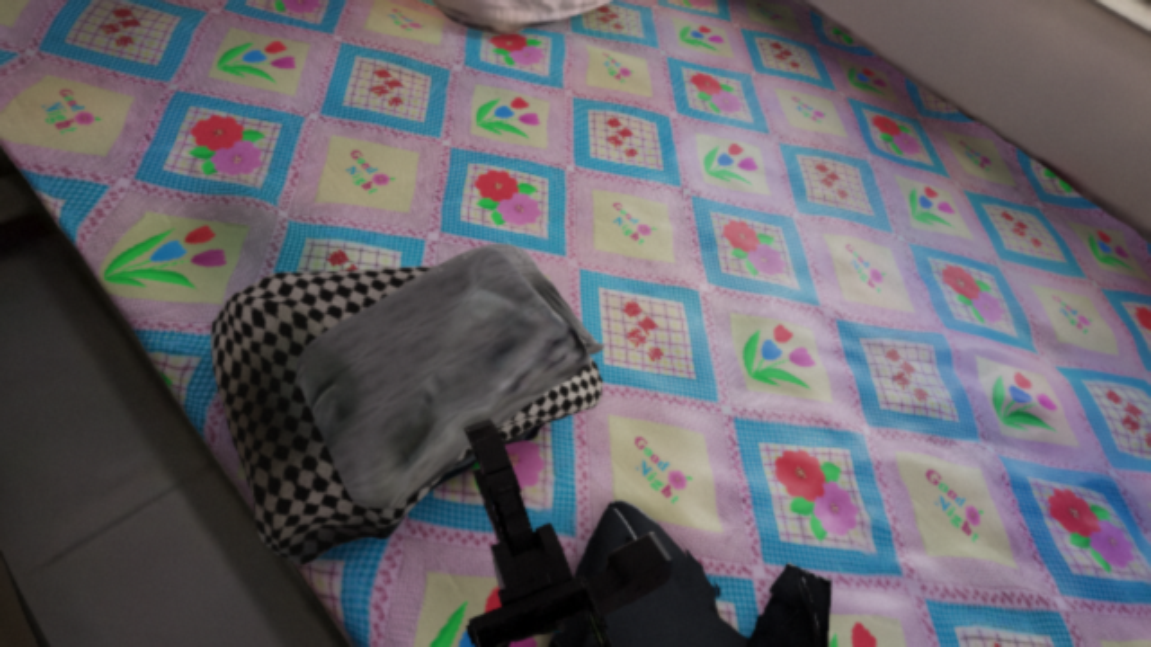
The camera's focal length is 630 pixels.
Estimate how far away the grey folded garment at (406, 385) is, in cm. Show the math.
Real size ≈ 31.4 cm
Opposite edges: (327, 445), (548, 280)
Size in the image = √((548 − 327)² + (445 − 280)²) = 276 px
Distance = focal length × real size ÷ size in the image = 630 × 31.4 ÷ 276 = 71.7 cm
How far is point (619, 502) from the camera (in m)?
0.80
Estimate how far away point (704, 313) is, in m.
1.08
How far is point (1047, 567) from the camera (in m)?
0.95
